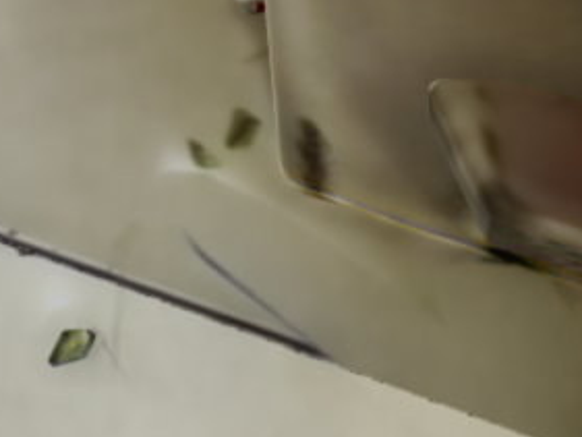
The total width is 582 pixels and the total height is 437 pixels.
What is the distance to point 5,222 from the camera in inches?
7.05

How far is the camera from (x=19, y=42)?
0.215 meters

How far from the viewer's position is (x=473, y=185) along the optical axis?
0.098 metres

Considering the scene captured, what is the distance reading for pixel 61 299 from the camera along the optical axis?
0.544ft

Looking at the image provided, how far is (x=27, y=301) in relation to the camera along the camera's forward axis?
0.166 m

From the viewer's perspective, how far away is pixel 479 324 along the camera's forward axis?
0.500 feet

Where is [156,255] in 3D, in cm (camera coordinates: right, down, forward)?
(-2.9, 0.9, 17.0)

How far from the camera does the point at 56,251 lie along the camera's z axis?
6.81 inches

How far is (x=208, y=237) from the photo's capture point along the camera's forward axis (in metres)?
0.172

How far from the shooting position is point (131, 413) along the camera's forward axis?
0.488 ft
